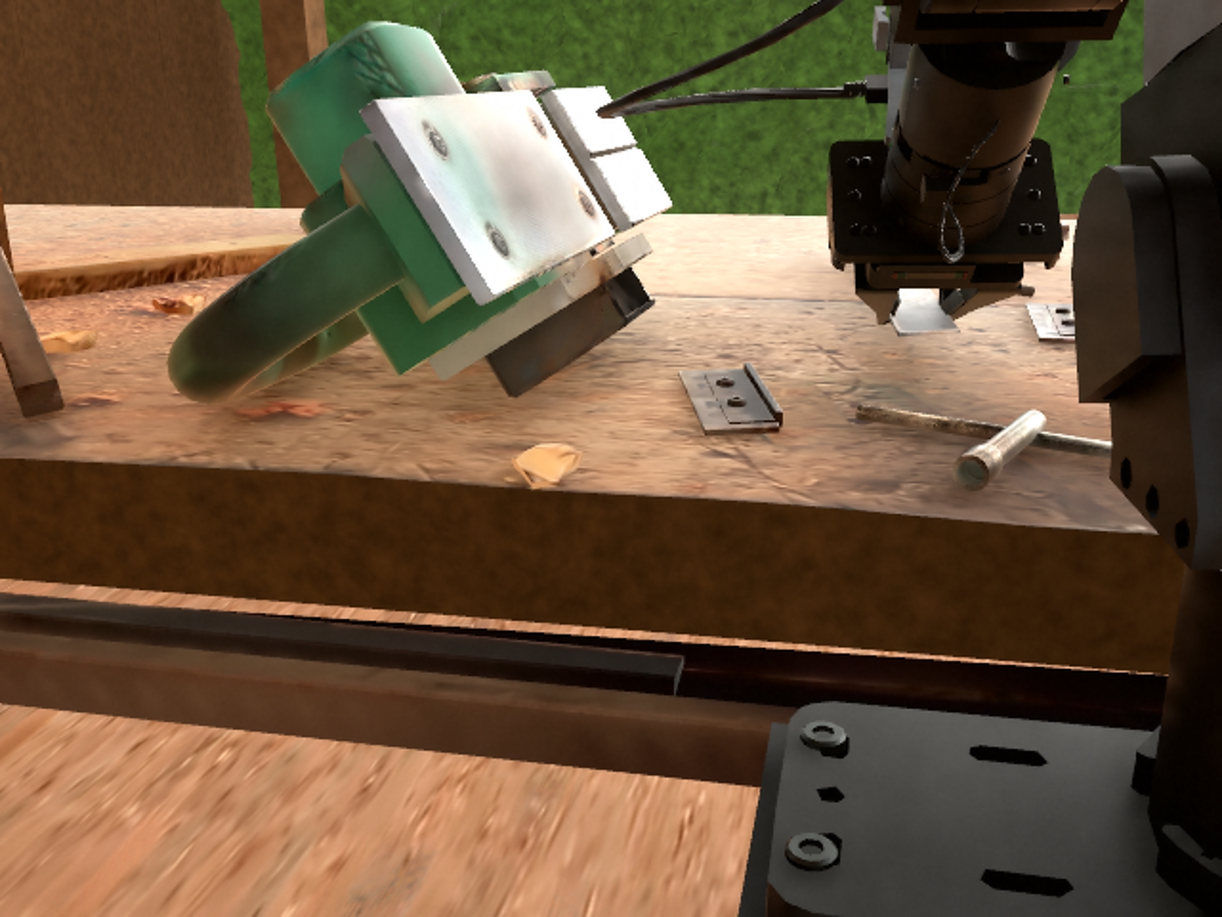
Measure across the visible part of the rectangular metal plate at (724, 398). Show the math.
Real size: about 3.7 cm
Opposite edges: (691, 406), (773, 396)
Size in the image = sqrt((773 - 691)^2 + (406 - 396)^2) = 83 px
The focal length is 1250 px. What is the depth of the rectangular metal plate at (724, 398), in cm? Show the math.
Distance from the camera = focal length * real size / size in the image = 1250 * 3.7 / 83 = 55.7 cm
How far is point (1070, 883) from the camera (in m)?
0.219
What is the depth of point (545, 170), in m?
0.570
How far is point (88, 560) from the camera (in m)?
0.534
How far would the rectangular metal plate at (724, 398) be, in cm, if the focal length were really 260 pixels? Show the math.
Distance from the camera = focal length * real size / size in the image = 260 * 3.7 / 83 = 11.6 cm
